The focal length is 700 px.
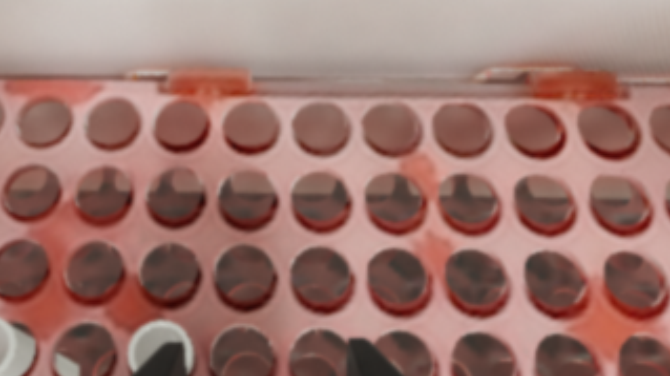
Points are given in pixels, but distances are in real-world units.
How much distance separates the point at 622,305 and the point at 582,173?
29mm

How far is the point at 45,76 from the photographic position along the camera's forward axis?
0.542ft

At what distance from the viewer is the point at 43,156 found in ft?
0.496

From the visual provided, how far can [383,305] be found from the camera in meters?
0.145

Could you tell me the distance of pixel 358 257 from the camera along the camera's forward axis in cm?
14.8

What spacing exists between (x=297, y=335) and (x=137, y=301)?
3.4 cm

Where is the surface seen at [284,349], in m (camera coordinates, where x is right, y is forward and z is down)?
(-0.010, 0.140, 0.032)

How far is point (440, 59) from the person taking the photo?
165 millimetres

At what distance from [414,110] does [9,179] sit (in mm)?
93

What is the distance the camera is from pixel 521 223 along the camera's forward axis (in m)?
0.154

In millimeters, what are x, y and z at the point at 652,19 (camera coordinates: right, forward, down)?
(66, 155, -35)

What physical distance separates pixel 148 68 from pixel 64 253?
1.93 inches

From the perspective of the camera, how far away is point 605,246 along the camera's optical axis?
153 millimetres

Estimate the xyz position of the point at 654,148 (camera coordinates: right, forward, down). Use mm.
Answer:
(70, 163, -9)

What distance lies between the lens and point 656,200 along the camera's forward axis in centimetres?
15.8

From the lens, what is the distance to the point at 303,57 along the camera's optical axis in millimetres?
163

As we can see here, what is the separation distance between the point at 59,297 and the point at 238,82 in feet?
0.205

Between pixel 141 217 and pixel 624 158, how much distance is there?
0.351ft
